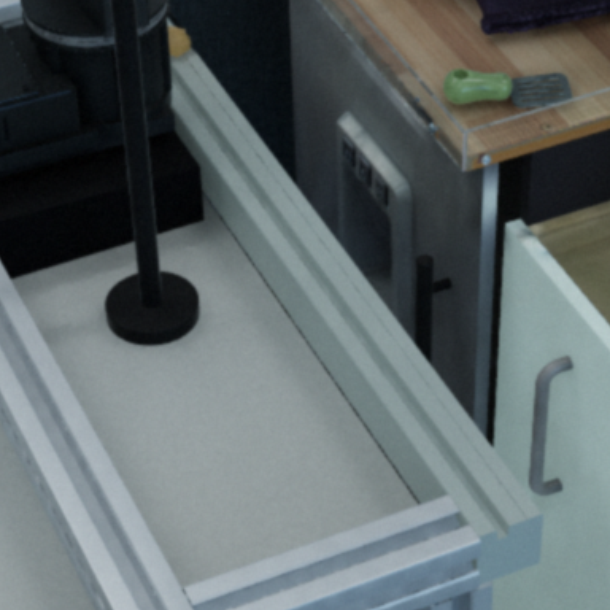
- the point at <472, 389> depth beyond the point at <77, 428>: 33 centimeters
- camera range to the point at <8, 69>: 138 centimeters
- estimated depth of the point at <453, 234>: 151 centimeters
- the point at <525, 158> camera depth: 144 centimeters
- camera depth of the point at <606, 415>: 140 centimeters
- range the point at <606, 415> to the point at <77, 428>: 37 centimeters
